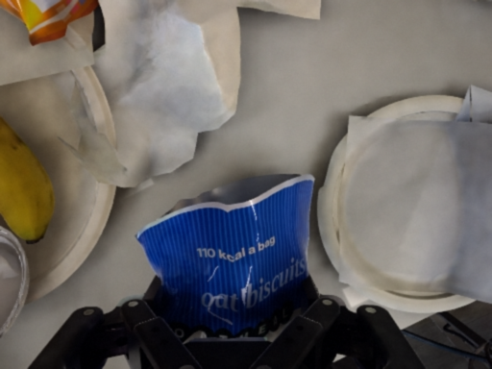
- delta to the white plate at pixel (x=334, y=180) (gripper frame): 2.7 in right / 2.2 in up / 1.1 in forward.
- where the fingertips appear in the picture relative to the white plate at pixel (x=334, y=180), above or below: Below.
